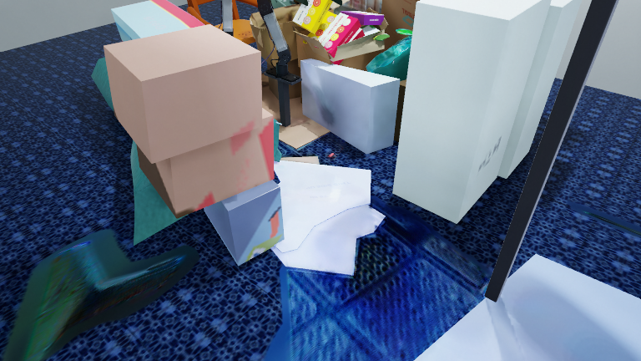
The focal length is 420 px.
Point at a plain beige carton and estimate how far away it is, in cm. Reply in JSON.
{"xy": [170, 88], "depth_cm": 123.0}
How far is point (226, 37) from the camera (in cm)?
146.0
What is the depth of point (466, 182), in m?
1.67
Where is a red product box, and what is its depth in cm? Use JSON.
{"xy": [332, 34], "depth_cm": 225.7}
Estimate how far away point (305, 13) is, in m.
2.28
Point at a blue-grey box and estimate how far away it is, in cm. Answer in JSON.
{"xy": [239, 213], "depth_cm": 149.3}
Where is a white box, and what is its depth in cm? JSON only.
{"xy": [340, 88], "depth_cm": 218.1}
